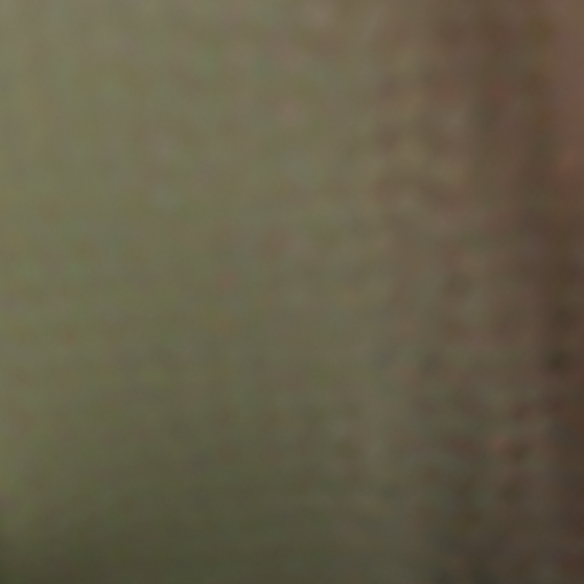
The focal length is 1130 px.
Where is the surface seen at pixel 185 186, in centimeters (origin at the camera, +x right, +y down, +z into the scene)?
(-0.8, -0.8, 8.9)

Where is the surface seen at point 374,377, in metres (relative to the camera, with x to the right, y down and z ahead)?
(0.007, 0.007, 0.094)

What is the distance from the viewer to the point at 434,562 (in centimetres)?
10.1

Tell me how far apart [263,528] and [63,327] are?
0.082ft

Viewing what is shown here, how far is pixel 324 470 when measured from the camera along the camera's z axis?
9.8 centimetres

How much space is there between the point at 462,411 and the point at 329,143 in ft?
0.083

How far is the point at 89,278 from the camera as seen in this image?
92 millimetres

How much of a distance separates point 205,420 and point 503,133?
3.4 centimetres

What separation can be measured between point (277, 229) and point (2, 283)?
2.3 cm

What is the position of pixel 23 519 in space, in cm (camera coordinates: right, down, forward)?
(-2.4, 2.0, 10.1)

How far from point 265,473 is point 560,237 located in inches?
1.27

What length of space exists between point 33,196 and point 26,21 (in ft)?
0.043

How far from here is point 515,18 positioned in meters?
0.082

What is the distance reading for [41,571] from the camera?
103 millimetres

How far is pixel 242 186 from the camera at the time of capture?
0.089 metres

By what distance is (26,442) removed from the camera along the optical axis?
3.87 inches

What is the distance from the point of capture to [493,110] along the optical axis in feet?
0.279

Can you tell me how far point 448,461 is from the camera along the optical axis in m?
0.097
